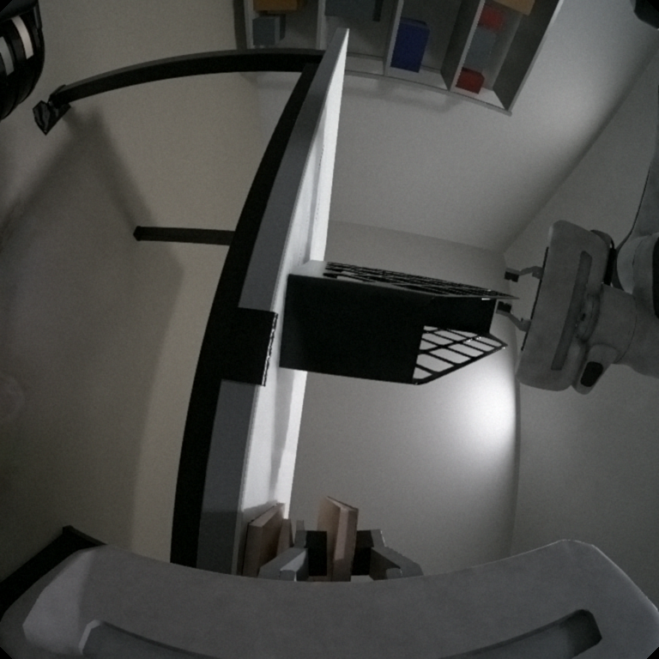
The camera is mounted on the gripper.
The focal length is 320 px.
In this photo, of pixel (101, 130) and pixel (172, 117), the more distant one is pixel (172, 117).
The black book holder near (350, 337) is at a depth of 23 centimetres.
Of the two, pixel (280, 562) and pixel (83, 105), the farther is pixel (83, 105).
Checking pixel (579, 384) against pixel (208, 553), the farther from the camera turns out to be pixel (579, 384).
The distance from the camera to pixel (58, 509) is 62 centimetres.
